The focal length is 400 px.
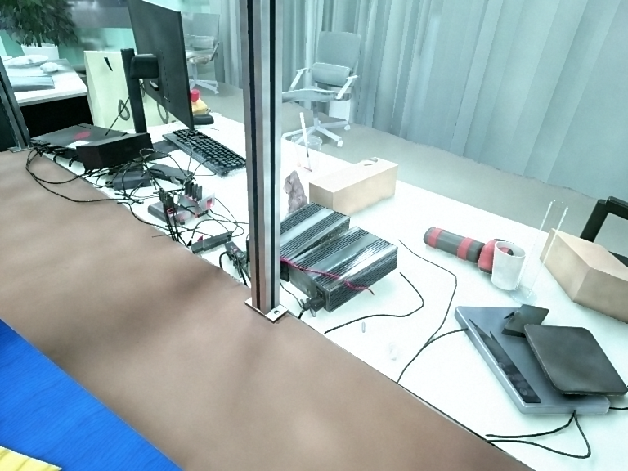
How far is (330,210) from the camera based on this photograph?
3.342 feet

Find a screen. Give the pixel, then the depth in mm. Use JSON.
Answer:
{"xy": [164, 66], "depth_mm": 1263}

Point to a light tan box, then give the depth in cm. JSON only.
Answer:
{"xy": [361, 183], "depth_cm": 109.6}

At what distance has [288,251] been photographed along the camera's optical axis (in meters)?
0.859

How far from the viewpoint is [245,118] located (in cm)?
57.3

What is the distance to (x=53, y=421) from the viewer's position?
1.542 ft

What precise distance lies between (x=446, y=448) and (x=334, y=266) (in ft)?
1.214

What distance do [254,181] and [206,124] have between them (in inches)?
47.10

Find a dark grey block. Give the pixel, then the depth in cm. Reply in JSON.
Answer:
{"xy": [213, 242], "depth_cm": 94.6}

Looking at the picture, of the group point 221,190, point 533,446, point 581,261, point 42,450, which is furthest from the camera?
point 221,190

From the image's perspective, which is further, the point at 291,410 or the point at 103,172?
the point at 103,172

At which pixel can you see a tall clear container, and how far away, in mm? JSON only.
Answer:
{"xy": [553, 209], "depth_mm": 739}

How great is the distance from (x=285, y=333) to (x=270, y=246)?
17.0cm

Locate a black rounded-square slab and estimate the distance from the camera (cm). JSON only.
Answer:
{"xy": [560, 356], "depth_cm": 67.7}

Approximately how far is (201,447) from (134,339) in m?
0.246

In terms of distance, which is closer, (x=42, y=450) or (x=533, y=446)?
(x=42, y=450)

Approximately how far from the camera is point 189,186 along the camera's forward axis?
1.048 m

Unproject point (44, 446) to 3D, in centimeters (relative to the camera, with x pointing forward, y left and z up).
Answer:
(44.5, 30.0, -23.5)

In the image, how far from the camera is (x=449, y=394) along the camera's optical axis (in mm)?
649

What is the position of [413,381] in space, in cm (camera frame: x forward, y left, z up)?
(66.6, -16.5, -24.3)

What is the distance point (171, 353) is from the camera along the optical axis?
2.236 ft

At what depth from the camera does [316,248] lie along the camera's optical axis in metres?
0.867
